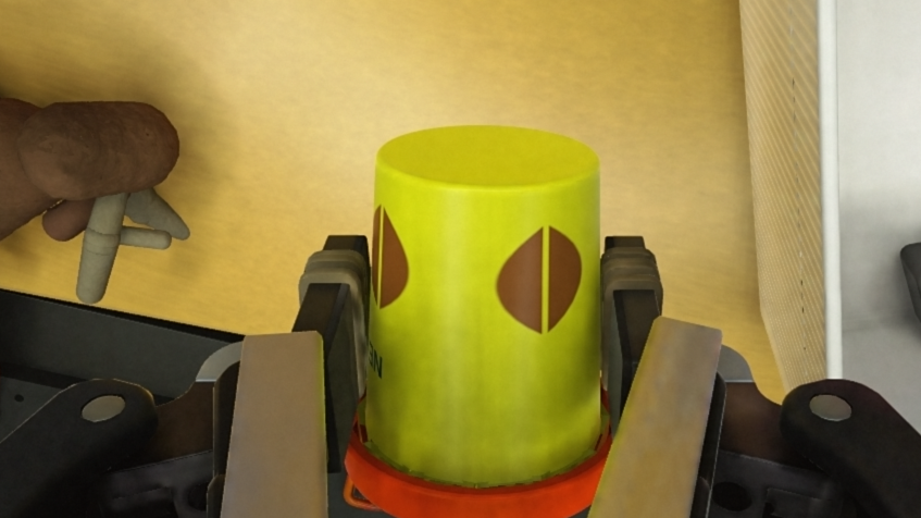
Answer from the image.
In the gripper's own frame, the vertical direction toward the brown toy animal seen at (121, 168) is down.
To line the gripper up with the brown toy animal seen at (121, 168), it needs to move 0.150 metres to the left.
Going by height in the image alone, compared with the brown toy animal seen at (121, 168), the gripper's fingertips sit lower.
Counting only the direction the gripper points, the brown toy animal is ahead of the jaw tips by 0.184 metres.
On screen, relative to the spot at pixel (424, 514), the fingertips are higher.
